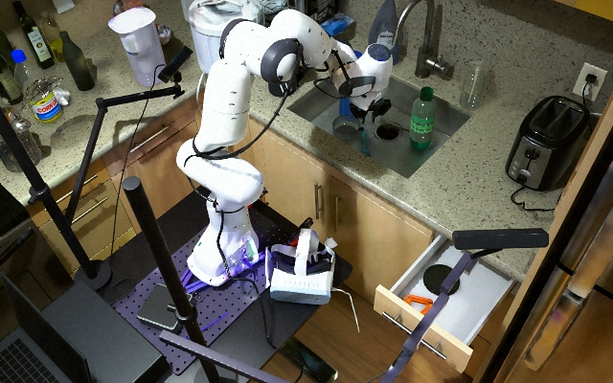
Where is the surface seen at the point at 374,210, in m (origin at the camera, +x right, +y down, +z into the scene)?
(0.226, 0.063, 1.857)

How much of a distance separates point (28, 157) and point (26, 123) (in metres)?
0.467

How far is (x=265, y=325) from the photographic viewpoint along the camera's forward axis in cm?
150.4

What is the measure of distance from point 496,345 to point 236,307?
788mm

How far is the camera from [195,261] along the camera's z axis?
1616 mm

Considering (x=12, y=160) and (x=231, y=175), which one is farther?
(x=12, y=160)

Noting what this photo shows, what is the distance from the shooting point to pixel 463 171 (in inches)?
68.82

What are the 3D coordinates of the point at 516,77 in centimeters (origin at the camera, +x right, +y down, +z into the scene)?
(70.5, -38.4, 185.8)

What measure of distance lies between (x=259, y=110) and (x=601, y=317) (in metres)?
1.256

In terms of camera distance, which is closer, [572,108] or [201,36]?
[572,108]

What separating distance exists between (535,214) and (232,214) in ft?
2.908

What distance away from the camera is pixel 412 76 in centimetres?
206.5

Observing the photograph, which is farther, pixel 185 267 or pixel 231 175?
pixel 185 267

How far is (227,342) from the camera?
5.018 ft

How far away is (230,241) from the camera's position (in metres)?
1.565

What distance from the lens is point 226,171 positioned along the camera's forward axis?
1.363 meters

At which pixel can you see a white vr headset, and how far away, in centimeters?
(316,285), 153.5 centimeters

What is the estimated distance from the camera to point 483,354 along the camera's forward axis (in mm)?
1931
